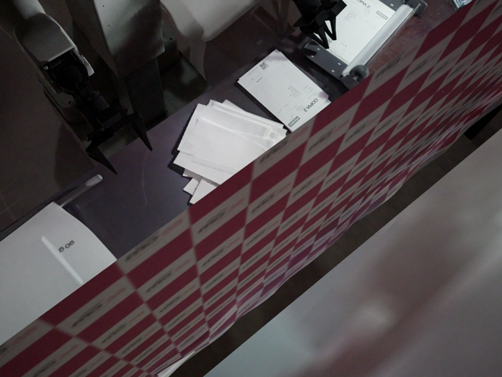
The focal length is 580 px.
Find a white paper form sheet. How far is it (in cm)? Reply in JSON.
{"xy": [280, 100], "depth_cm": 148.5}
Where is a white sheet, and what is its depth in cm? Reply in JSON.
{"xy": [188, 187], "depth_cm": 139.3}
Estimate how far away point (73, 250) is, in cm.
129.4
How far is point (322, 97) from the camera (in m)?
1.494
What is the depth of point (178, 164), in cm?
140.8
